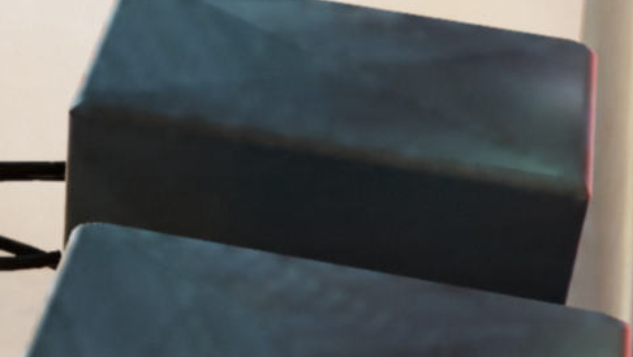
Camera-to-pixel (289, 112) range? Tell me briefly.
Depth: 21 inches.
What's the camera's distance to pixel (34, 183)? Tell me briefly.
Roughly 26 inches from the viewpoint.
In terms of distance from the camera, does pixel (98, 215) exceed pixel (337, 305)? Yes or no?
Yes
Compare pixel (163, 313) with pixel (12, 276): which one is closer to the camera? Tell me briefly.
Closer: pixel (163, 313)
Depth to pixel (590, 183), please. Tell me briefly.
Estimated at 21 inches.
